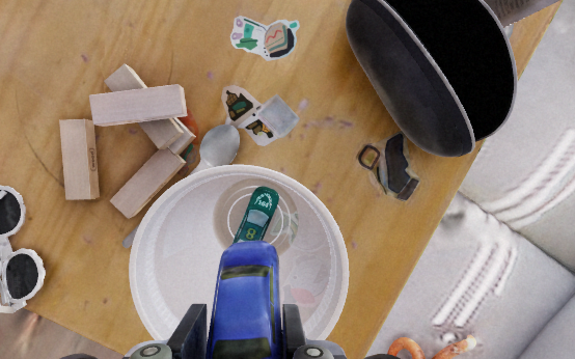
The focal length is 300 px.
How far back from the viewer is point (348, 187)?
0.296m

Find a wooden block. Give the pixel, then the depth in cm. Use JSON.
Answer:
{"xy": [164, 136], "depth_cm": 25.6}

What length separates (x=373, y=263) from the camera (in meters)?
0.303

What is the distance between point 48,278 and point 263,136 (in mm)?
263

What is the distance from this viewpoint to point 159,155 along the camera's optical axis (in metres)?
0.272

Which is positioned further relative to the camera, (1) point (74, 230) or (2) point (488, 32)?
(1) point (74, 230)

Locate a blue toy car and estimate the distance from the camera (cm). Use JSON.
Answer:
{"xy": [239, 342], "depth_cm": 11.6}

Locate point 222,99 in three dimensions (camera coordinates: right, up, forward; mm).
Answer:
(-63, 78, 285)

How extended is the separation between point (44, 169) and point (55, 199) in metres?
0.032

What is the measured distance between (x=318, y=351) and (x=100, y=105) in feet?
0.818

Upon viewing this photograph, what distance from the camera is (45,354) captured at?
1245mm

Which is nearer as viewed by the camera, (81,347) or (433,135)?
(433,135)

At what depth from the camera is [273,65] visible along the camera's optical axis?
0.935 feet

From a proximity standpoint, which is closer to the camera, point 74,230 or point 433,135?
point 433,135

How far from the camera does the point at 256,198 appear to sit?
27.6cm

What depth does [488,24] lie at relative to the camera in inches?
9.55

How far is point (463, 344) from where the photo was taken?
2.618ft

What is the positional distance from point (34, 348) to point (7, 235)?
4.746 ft

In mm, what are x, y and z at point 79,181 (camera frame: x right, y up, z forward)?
(-197, -1, 270)
